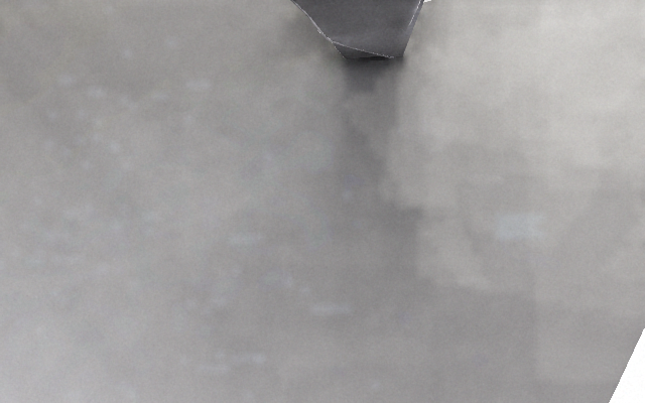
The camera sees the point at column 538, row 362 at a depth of 9.4 centimetres.
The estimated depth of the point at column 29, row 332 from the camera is 10.2 centimetres.
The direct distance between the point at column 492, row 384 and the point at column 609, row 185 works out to 4.2 centimetres.
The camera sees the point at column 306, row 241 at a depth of 10.8 centimetres.
